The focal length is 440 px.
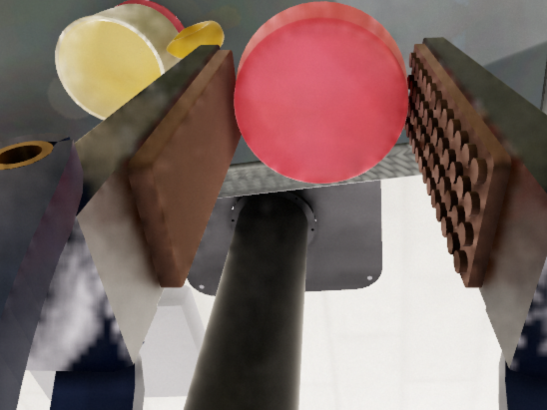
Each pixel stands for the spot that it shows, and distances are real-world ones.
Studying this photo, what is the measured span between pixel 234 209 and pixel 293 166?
0.879 meters

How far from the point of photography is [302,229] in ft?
2.974

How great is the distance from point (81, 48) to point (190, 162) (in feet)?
1.307

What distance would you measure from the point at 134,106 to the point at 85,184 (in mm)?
23

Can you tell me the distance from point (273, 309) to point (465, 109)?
649mm

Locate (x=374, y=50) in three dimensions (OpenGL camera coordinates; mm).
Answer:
(20, 30, -83)

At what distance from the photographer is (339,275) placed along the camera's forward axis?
42.06 inches

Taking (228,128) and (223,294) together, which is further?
(223,294)

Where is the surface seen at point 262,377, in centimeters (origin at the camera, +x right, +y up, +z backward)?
(-1.4, -22.6, -58.5)

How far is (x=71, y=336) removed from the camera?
0.168ft

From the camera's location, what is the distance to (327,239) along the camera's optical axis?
1.010 metres

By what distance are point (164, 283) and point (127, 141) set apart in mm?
20

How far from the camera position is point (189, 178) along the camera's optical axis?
0.066 m

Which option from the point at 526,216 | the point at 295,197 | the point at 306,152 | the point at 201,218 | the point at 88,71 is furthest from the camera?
the point at 295,197

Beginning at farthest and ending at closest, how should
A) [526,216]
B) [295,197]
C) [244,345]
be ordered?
[295,197], [244,345], [526,216]

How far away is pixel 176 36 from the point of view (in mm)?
401

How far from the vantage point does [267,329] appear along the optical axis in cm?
64.9

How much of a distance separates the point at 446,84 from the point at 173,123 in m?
0.043

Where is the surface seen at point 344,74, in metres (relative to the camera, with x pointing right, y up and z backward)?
(0.014, 0.026, -0.086)

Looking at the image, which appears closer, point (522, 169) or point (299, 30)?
point (522, 169)

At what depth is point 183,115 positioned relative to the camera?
0.213 ft

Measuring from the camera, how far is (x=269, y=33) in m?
0.085

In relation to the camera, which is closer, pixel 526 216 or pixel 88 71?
pixel 526 216
